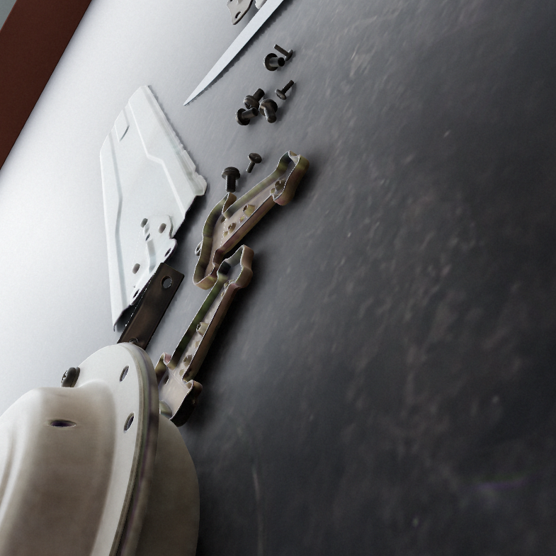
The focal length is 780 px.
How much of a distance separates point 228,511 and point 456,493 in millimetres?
118

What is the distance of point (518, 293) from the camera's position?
8.32 inches

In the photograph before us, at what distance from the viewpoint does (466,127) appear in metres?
0.272

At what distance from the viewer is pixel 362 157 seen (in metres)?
0.331

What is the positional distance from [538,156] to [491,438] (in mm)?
88

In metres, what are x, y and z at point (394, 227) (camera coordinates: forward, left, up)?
(0.283, -0.042, 0.019)

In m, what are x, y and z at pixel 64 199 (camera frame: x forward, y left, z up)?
(1.044, 0.287, 0.106)

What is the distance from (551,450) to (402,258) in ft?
0.339

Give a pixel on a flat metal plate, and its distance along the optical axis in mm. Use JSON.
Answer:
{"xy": [146, 323], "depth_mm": 462}

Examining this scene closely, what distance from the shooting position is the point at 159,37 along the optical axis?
3.239 feet

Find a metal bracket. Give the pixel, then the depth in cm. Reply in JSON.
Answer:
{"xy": [259, 199], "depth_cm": 39.8}

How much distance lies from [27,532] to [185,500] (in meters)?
0.057

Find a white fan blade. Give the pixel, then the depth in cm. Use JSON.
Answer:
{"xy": [146, 168], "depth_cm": 66.9}

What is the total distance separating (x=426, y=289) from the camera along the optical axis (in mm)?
249

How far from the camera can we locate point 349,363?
0.875 feet

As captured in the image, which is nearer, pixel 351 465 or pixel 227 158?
pixel 351 465

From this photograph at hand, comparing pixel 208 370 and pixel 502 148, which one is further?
pixel 208 370

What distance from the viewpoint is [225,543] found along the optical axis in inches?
11.11

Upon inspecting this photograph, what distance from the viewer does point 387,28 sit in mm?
372

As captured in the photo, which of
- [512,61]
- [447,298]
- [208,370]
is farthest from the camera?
[208,370]
